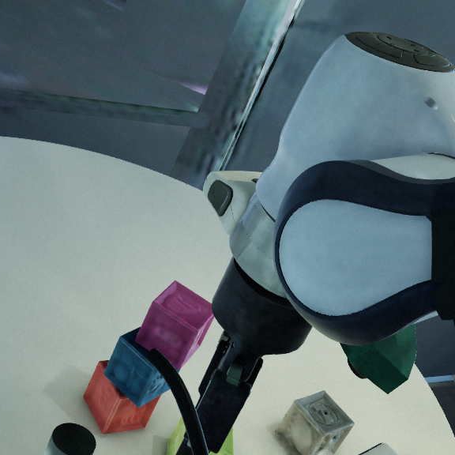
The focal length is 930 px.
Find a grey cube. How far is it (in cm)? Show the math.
Pixel: (330, 428)
Edges: (289, 450), (337, 405)
Span in the image = sqrt((337 - 289)^2 + (450 - 405)^2) = 66 px
Real span: about 7.6 cm
Distance = focal length * real span / span in the image = 930 * 7.6 / 66 = 107.1 cm
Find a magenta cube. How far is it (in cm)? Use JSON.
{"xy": [177, 333], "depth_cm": 92.6}
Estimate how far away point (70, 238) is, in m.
1.25
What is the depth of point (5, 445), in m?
0.92
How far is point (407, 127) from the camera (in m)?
0.56
